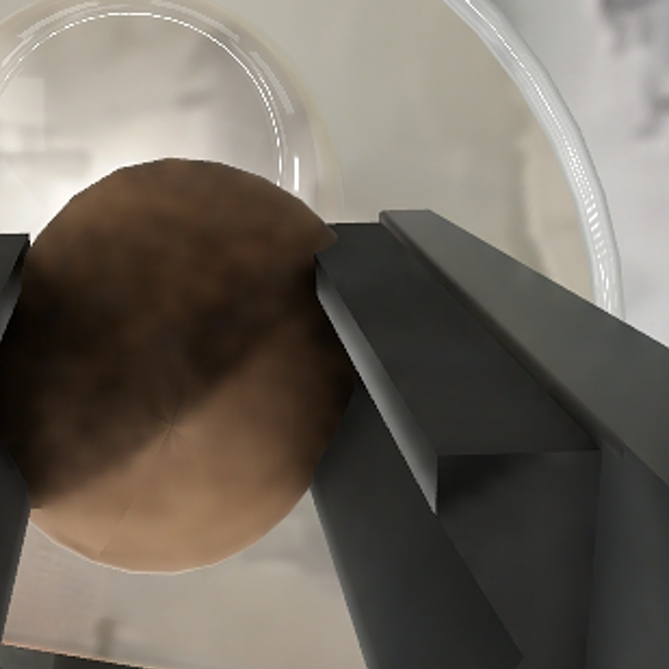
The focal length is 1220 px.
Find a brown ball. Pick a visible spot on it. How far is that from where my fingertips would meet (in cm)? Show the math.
Where the fingertips would meet: at (166, 346), depth ≈ 11.0 cm
Brown ball: at (211, 351), depth ≈ 9.1 cm
Forward = object depth − fingertip depth = 9.1 − 11.0 = -1.9 cm
Right of the fingertips ≈ 0.3 cm
Down from the fingertips ≈ 0.0 cm
Total distance = √(forward² + right² + down²) = √((-1.9)² + 0.3² + 0.0²) = 1.9 cm
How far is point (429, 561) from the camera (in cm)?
7.3
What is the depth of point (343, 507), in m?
0.091
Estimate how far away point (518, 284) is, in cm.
8.2
